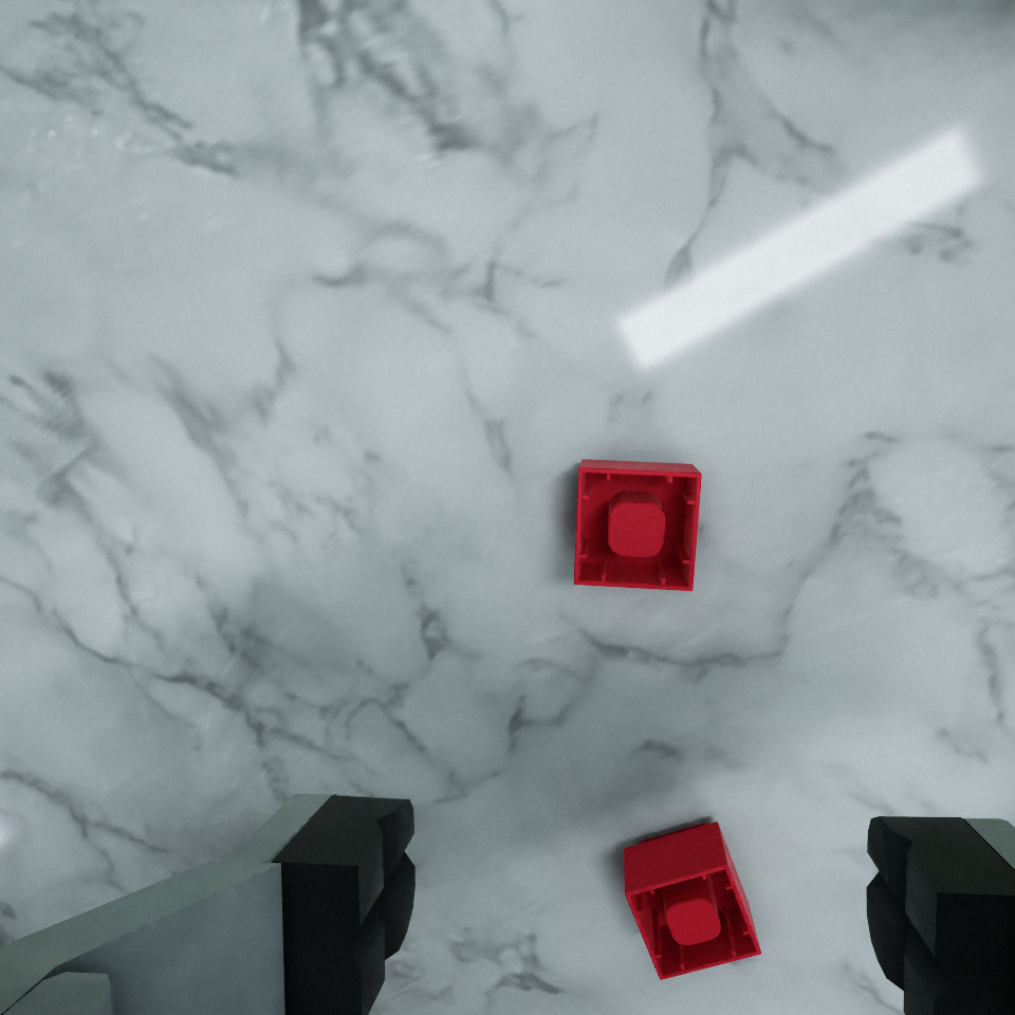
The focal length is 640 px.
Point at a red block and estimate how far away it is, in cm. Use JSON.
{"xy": [658, 540], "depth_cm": 16.9}
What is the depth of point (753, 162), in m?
0.172
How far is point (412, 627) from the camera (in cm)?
20.3
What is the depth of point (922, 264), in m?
0.174
